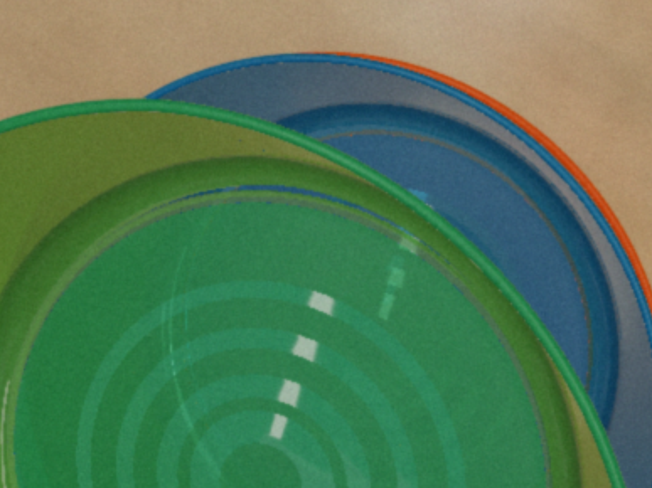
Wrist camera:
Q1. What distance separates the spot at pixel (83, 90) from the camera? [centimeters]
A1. 29.3cm

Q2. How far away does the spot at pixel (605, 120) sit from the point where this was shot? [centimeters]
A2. 26.3cm

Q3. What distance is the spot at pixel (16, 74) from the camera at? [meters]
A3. 0.297m

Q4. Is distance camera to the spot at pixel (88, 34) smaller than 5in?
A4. No

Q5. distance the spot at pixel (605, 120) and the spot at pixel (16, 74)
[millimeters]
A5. 129mm

